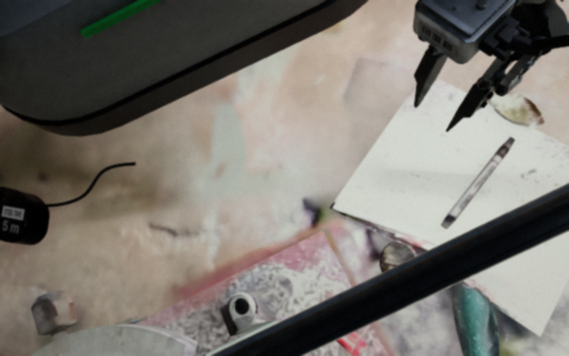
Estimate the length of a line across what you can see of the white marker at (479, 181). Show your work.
Real size ≈ 11.6 cm
Endpoints: (449, 220), (513, 138)
Apparent size = √((513 − 449)² + (220 − 138)²) = 104 px
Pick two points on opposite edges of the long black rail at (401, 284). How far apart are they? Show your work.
Real size ≈ 2.8 cm
Endpoints: (396, 272), (411, 304)
Apparent size = √((411 − 396)² + (304 − 272)²) = 35 px
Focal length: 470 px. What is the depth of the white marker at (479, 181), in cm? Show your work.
Depth = focal length × real size / apparent size = 470 × 11.6 / 104 = 52.4 cm
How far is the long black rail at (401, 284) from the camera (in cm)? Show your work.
Depth = focal length × real size / apparent size = 470 × 2.8 / 35 = 37.6 cm
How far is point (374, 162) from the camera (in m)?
0.555
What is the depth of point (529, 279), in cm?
48.7
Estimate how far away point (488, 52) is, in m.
0.265
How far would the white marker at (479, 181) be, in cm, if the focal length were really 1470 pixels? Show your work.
Depth = focal length × real size / apparent size = 1470 × 11.6 / 104 = 164.0 cm
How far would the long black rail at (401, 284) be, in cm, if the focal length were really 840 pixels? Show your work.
Depth = focal length × real size / apparent size = 840 × 2.8 / 35 = 67.2 cm
